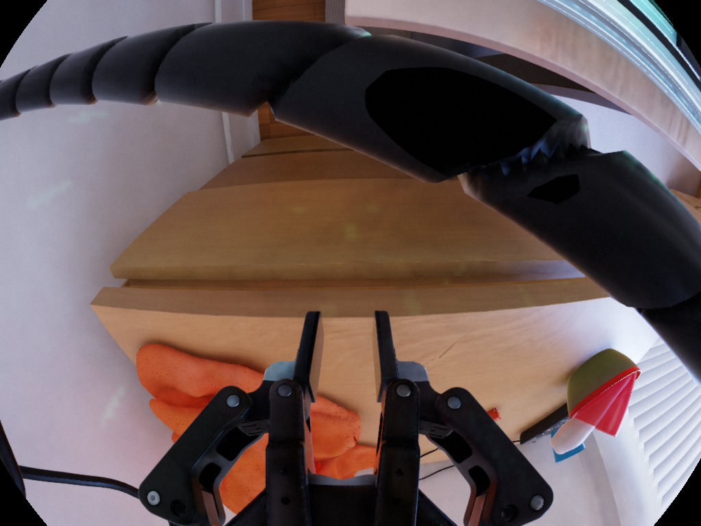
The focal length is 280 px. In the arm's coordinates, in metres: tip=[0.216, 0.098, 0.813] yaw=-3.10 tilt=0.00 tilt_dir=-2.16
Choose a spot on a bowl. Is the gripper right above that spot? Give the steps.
Bowl: pixel (580, 378)
Where the gripper would land: (349, 119)
Error right in the picture ≈ 0.287 m
Error up in the picture ≈ -0.156 m
Picture right, in the arm's axes = (cos(yaw), sin(yaw)) = (cos(-3.10), sin(-3.10)) = (-0.999, -0.042)
Picture up, in the arm's axes = (-sin(yaw), cos(yaw)) = (0.042, -0.999)
Move = error right * picture right + error up * picture up = 0.287 * (-0.999, -0.042) + (-0.156) * (0.042, -0.999) = (-0.293, 0.144) m
New position = tip + move = (0.216, 0.098) + (-0.293, 0.144) = (-0.077, 0.242) m
Length of the move = sqrt((-0.293)^2 + 0.144^2) = 0.326 m
Lined up (within 0.02 m)? 0.326 >= 0.02, so no
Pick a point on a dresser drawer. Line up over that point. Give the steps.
Dresser drawer: pixel (380, 211)
Where the gripper would land: (349, 119)
Error right in the picture ≈ 0.034 m
Error up in the picture ≈ -0.025 m
Picture right, in the arm's axes = (cos(yaw), sin(yaw)) = (cos(-3.10), sin(-3.10)) = (-0.999, -0.042)
Picture up, in the arm's axes = (-sin(yaw), cos(yaw)) = (0.042, -0.999)
Move = error right * picture right + error up * picture up = 0.034 * (-0.999, -0.042) + (-0.025) * (0.042, -0.999) = (-0.035, 0.024) m
New position = tip + move = (0.216, 0.098) + (-0.035, 0.024) = (0.181, 0.122) m
Length of the move = sqrt((-0.035)^2 + 0.024^2) = 0.042 m
Lined up to begin with (within 0.02 m)? 0.042 >= 0.02, so no
